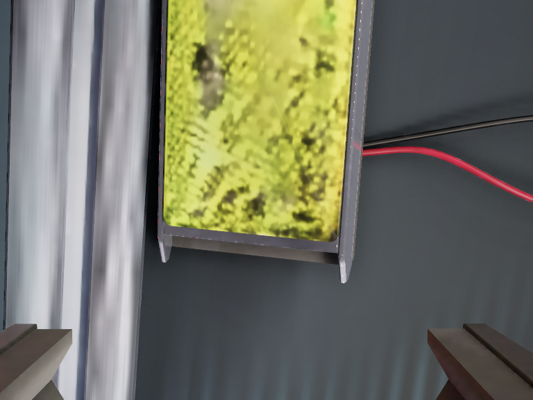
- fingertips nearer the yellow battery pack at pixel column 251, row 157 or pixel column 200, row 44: the yellow battery pack
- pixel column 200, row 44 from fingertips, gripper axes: left: 1 centimeter, up: 8 centimeters, forward: 4 centimeters
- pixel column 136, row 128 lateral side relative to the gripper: left
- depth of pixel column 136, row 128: 19 centimeters
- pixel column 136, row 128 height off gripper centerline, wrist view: up: 5 centimeters
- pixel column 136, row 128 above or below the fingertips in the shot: above
